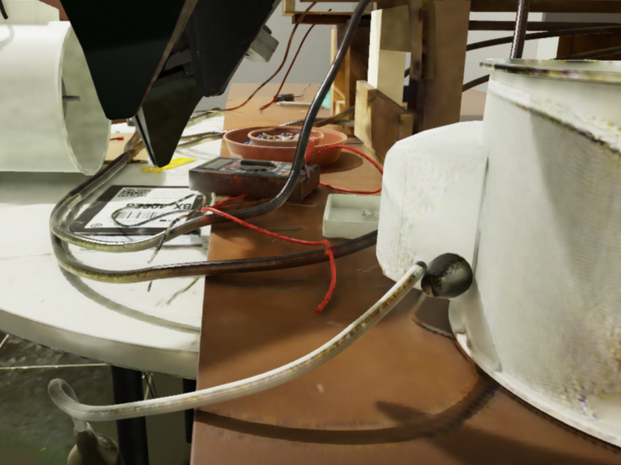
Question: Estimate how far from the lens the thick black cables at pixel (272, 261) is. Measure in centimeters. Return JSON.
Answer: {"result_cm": 37.6}

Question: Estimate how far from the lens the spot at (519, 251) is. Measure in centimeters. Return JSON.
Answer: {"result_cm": 26.5}

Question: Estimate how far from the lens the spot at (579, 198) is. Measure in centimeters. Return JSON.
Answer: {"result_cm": 23.5}

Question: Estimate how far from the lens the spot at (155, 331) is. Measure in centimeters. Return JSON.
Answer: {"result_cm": 38.0}

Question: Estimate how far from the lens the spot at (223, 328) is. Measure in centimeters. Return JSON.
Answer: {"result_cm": 32.3}

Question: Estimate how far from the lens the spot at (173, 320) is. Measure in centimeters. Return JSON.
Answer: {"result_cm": 39.5}

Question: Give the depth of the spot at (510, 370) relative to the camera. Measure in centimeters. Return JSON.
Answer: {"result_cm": 27.7}

